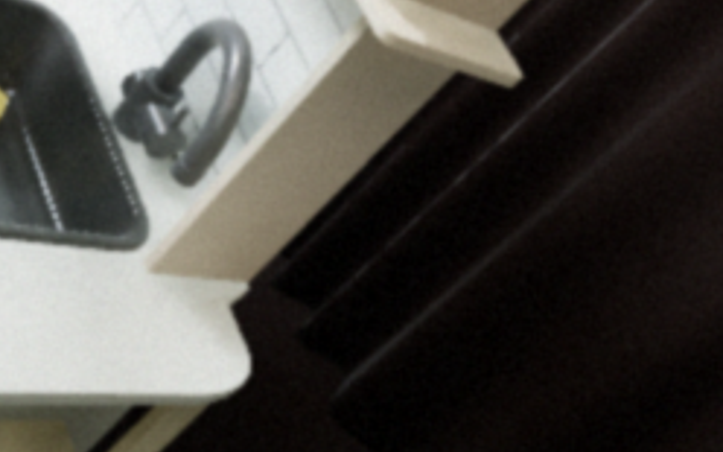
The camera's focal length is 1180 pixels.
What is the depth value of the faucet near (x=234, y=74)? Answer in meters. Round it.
Around 0.8 metres.
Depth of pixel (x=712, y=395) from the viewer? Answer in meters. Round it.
Around 1.4 metres.
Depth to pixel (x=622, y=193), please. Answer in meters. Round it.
Around 1.5 metres.
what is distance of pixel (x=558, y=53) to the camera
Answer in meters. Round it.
Around 1.6 metres.
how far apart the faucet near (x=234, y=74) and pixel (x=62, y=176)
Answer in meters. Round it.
Around 0.2 metres.
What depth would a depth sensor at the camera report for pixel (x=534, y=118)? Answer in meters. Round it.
Around 1.6 metres.
